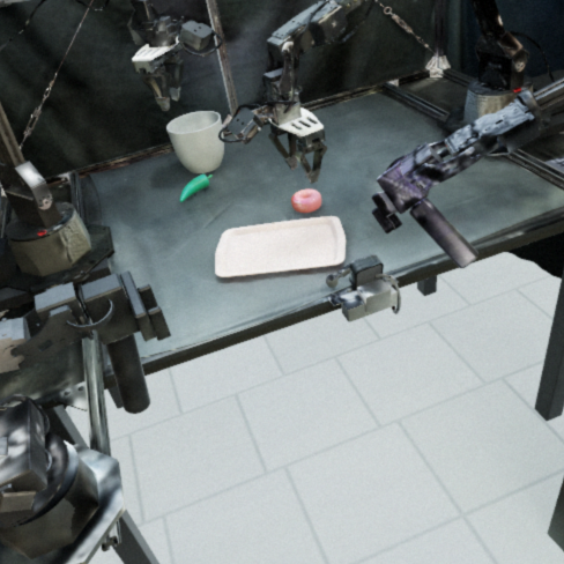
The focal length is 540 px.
### Tell me how far into the scene pixel <346, 88> sits, measured from the camera. Give it in m. Leave out the unit.
1.505

### How much distance lies between the pale pinkish-white tray @ <289, 236> and the grey container @ <194, 145>, point to point? Give it in m. Leave out the unit.
0.360

### Find the distance between the pale pinkish-white tray @ <289, 236> and the camera. Give it in m. Leave out the unit.
0.992

### At what distance from the camera does pixel <497, 128> appear? Give it in m. Leave out the unit.
0.623

### how far past the grey container @ <194, 145> is pixel <544, 240>, depth-wise
Give it in m. Leave out the unit.
0.338

### What's the straight distance from pixel <73, 484> over to pixel <7, 420>? Give it in m. Leave out the unit.
0.093

